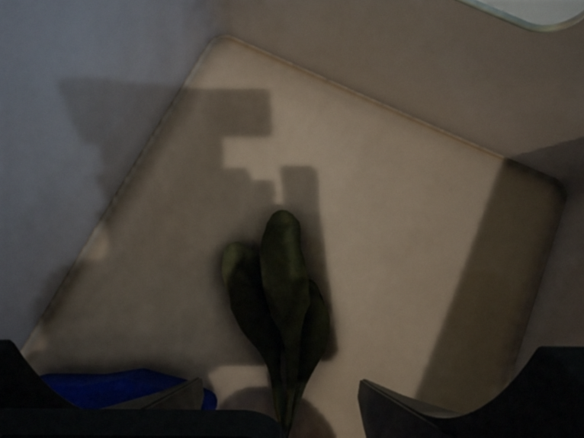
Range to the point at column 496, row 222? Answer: 9.0 inches.
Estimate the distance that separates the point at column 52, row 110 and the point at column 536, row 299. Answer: 11.2 inches.
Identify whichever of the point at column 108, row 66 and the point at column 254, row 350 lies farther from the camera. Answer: The point at column 254, row 350.
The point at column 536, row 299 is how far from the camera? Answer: 8.4 inches.
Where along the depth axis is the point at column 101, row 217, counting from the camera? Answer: 8.6 inches.
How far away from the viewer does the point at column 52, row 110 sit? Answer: 6.0 inches.
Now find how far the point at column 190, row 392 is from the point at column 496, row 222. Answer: 8.3 inches.
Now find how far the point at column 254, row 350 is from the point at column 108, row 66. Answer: 6.9 inches.
